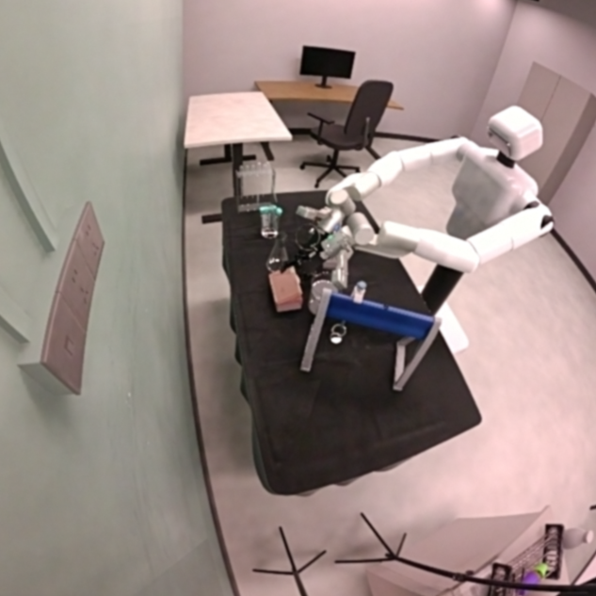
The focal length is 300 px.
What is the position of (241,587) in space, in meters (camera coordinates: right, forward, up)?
(-0.254, 0.918, -1.309)

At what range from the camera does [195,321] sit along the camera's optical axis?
5.737ft

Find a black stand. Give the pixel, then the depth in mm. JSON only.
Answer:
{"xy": [390, 557], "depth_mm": 853}

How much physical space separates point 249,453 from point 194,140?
1.840 metres

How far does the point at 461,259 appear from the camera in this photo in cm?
75.7

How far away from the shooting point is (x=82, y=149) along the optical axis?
391mm

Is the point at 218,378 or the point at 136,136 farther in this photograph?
the point at 218,378

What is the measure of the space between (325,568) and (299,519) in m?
0.288

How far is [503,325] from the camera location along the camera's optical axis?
6.507 feet

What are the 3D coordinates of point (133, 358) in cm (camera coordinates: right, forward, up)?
(-38.2, 62.5, -14.0)

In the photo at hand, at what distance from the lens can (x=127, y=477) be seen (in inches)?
16.24

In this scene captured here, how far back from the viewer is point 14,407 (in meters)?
0.186

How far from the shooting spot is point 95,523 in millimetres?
254

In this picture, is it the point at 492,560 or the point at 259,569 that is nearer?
the point at 492,560

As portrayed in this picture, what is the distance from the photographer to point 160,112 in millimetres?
1228

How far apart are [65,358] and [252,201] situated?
114.5cm

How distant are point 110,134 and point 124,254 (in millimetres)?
297

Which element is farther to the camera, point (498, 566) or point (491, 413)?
point (491, 413)

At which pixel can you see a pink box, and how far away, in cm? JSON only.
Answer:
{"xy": [283, 284], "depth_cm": 92.7}
